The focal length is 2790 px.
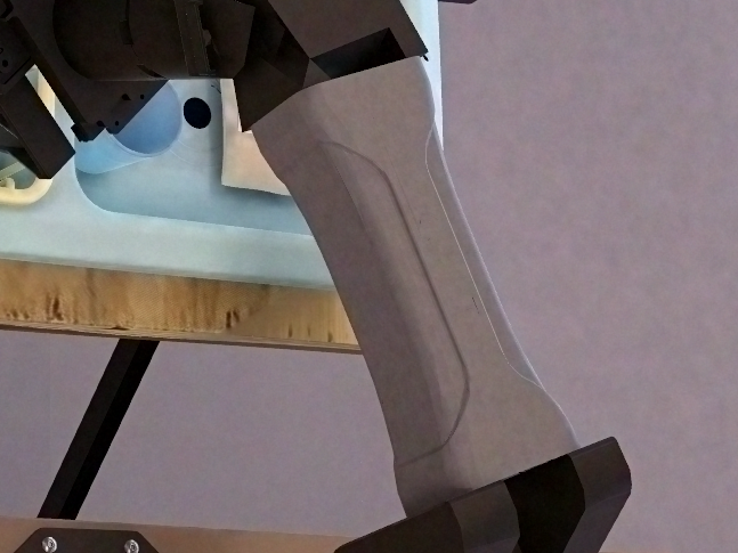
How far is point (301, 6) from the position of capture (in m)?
1.155

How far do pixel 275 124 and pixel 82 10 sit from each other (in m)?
0.149

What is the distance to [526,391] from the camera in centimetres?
115.2

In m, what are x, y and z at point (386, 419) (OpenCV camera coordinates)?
(0.007, 0.060, 1.172)

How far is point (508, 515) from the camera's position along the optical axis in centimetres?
112.7

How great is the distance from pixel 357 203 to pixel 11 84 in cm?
22.4

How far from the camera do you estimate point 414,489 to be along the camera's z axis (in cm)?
115.5

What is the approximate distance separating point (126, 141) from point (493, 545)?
1.569ft

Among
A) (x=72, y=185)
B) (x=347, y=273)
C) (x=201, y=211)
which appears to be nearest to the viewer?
(x=347, y=273)

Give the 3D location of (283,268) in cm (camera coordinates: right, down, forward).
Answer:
(-4.6, -0.4, 150.5)

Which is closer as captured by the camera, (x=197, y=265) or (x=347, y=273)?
(x=347, y=273)

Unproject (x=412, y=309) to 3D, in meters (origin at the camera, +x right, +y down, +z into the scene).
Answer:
(0.018, 0.014, 1.142)

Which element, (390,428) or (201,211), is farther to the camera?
(201,211)

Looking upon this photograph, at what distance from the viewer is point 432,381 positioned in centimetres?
113.9

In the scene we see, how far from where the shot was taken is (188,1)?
1.174 meters

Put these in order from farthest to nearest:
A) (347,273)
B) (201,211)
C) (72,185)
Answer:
(201,211) > (72,185) > (347,273)

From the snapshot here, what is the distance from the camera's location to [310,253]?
4.973ft

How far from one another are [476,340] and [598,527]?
0.098 metres

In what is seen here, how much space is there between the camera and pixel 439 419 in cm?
113.7

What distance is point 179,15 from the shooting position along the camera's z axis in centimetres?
118.9

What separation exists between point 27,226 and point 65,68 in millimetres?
163

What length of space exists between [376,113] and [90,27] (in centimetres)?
17.6

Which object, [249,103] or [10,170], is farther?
[10,170]
